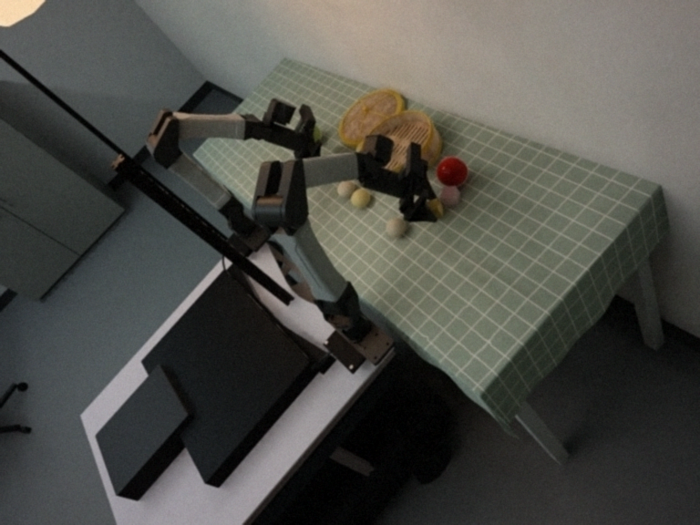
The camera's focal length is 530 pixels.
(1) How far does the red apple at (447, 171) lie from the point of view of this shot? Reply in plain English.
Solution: Maybe 127 cm.
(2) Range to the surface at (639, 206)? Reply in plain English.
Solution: Roughly 105 cm from the viewpoint.
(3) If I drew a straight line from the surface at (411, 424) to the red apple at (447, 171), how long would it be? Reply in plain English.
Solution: About 82 cm, straight-line.
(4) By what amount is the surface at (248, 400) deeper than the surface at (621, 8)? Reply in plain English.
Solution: Estimated 50 cm.
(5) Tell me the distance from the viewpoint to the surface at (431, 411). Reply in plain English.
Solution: About 165 cm.
